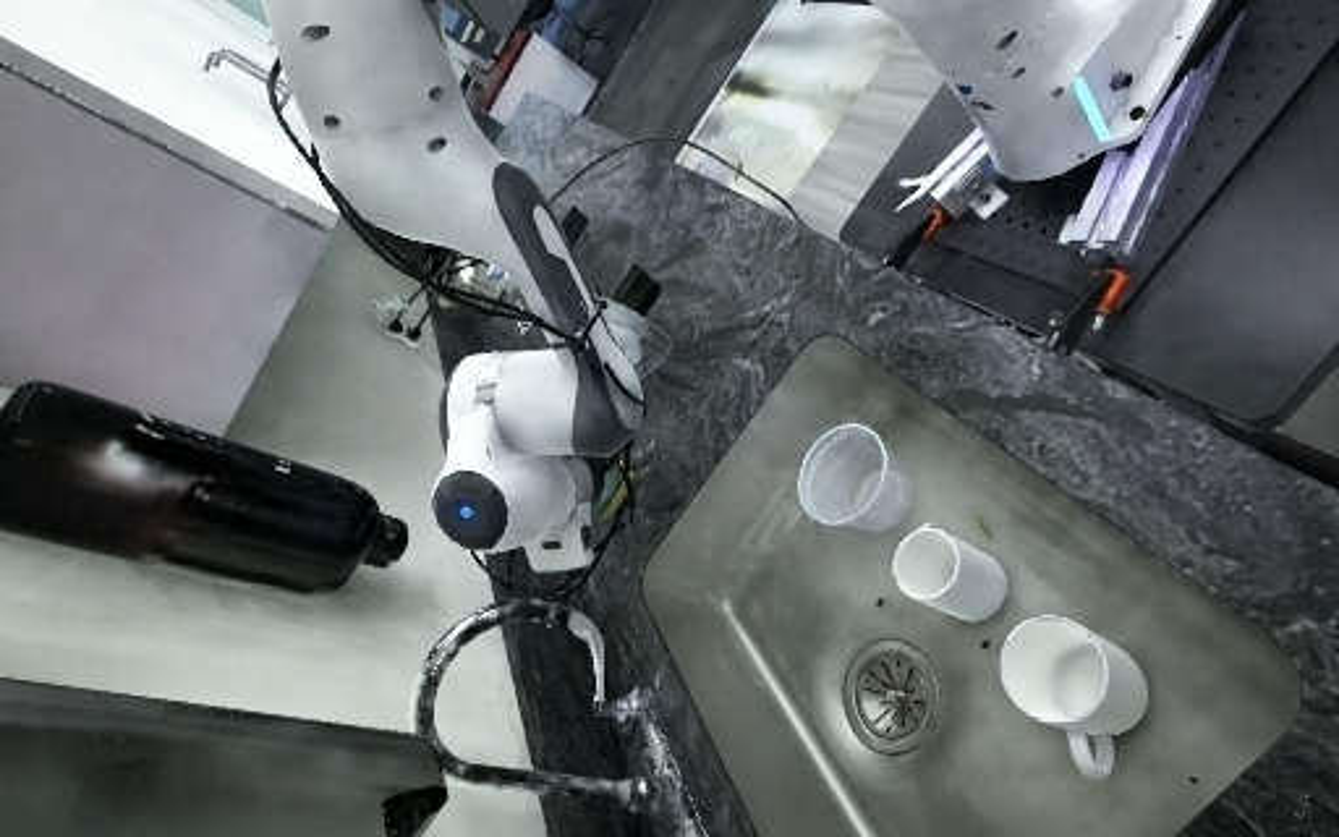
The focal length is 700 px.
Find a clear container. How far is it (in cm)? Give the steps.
Position in the image: (825, 482)
Endpoints: (813, 445), (894, 525)
Size in pixels = √((894 − 813)² + (525 − 445)²) = 114 px
Real size ≈ 12.7 cm
Depth = focal length × real size / size in pixels = 700 × 12.7 / 114 = 78.0 cm
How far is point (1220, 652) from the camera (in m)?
0.53
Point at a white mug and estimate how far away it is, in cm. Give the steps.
Position in the image: (976, 574)
Endpoints: (899, 546), (1000, 606)
Size in pixels = √((1000 − 899)² + (606 − 546)²) = 117 px
Real size ≈ 10.5 cm
Depth = focal length × real size / size in pixels = 700 × 10.5 / 117 = 62.8 cm
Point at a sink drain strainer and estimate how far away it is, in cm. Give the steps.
Position in the image: (890, 694)
Endpoints: (855, 695), (925, 695)
Size in pixels = 925 − 855 = 70 px
Real size ≈ 7.5 cm
Depth = focal length × real size / size in pixels = 700 × 7.5 / 70 = 75.0 cm
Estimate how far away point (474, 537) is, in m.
0.58
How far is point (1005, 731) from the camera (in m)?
0.62
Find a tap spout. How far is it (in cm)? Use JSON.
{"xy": [498, 780], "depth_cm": 57.4}
